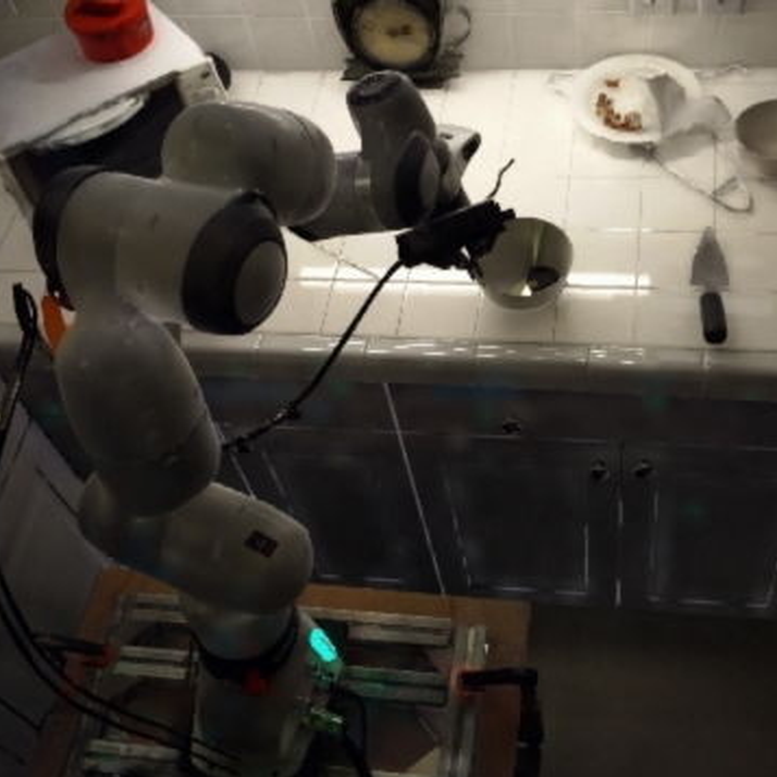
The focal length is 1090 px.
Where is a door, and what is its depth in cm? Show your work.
Pixel: (534, 508)
Opposite edges: (422, 515), (617, 524)
Apparent size = sqrt((617 - 422)^2 + (524 - 515)^2) = 195 px
Physical size ≈ 33.9 cm
Distance from the camera = focal length * physical size / apparent size = 1090 * 33.9 / 195 = 189.5 cm
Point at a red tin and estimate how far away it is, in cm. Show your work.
Pixel: (103, 22)
Opposite edges: (70, 31), (153, 31)
Apparent size = 153 - 70 = 83 px
Physical size ≈ 12.0 cm
Distance from the camera = focal length * physical size / apparent size = 1090 * 12.0 / 83 = 157.6 cm
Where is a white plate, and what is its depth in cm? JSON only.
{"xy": [608, 72], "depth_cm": 177.8}
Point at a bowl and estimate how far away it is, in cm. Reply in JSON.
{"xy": [558, 253], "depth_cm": 152.9}
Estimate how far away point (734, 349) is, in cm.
146.3
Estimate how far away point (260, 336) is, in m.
1.562
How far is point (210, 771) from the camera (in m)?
1.281
